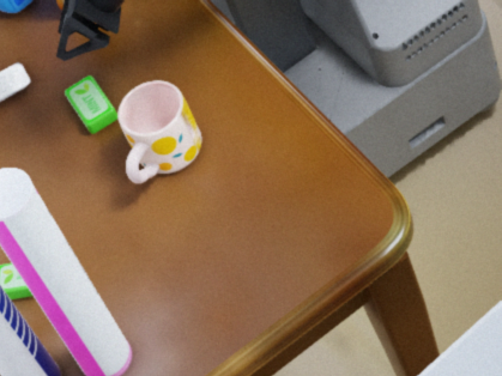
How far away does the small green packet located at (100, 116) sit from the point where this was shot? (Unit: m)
2.61 m

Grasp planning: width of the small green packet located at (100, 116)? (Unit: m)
0.05 m

